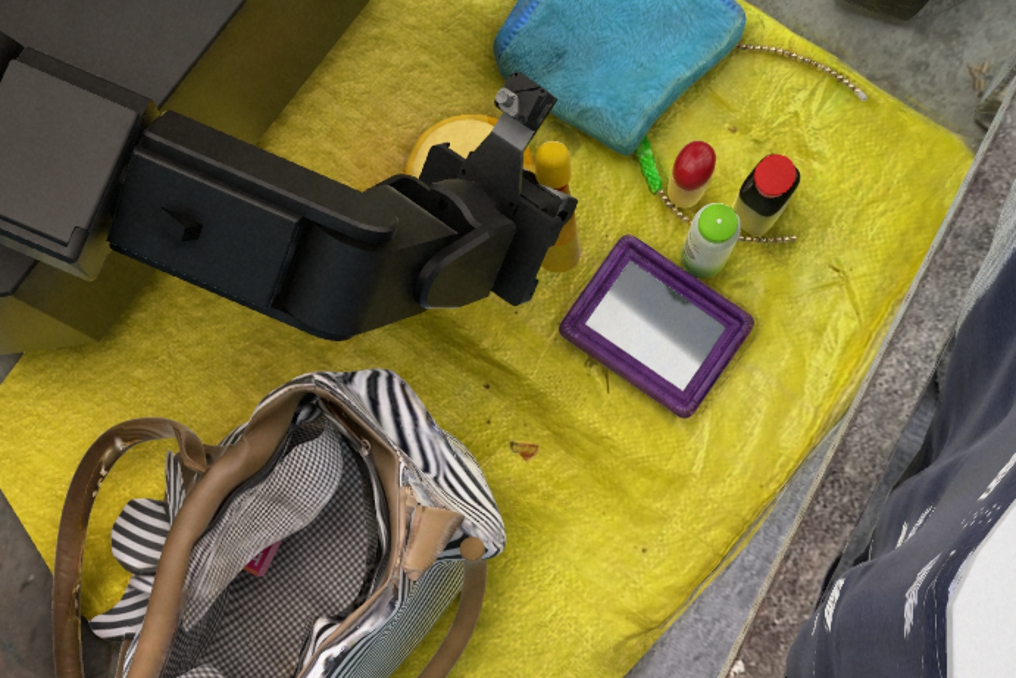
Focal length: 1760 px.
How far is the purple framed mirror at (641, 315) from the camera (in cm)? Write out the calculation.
Actual size ≈ 11.9 cm
Edges: (589, 280), (723, 371)
Apparent size = √((723 - 589)² + (371 - 280)²) = 162 px
Distance from the camera = focal length · actual size / apparent size = 1760 · 11.9 / 162 = 129.3 cm
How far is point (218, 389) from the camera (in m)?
1.313
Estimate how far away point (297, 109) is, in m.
1.331
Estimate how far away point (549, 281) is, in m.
1.312
